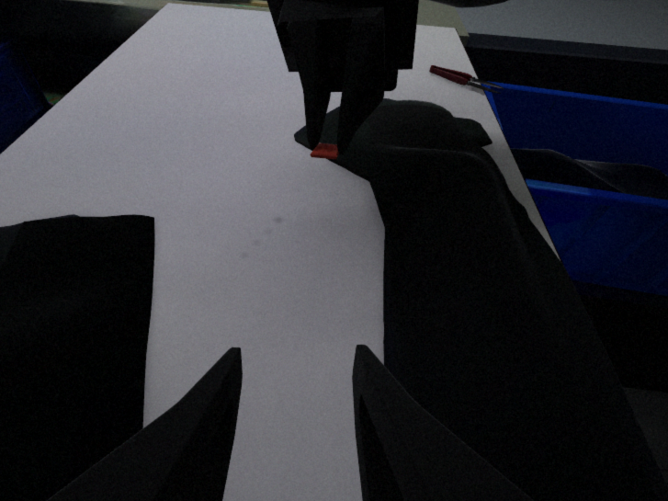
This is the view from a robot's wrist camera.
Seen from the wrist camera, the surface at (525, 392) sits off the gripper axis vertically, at 9.3 cm down.
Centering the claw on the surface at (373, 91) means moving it 5.0 cm to the right and 6.0 cm up.
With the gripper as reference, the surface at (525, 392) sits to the right.
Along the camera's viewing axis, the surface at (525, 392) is 21.8 cm out.
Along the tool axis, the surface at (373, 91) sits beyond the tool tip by 20.8 cm.
